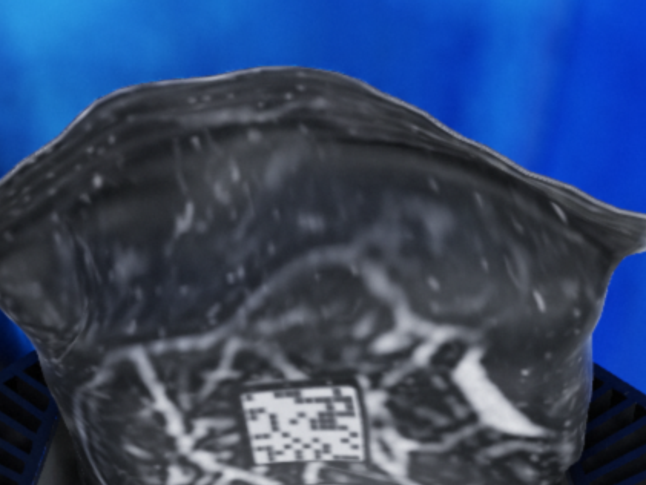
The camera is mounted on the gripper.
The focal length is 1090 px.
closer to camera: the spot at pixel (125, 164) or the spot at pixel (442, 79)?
Should be the spot at pixel (125, 164).

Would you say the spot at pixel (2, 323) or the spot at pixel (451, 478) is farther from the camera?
It's the spot at pixel (2, 323).

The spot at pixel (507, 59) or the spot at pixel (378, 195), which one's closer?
The nearer one is the spot at pixel (378, 195).

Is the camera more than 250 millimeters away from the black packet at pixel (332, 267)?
No.

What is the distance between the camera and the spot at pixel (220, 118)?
117 millimeters.

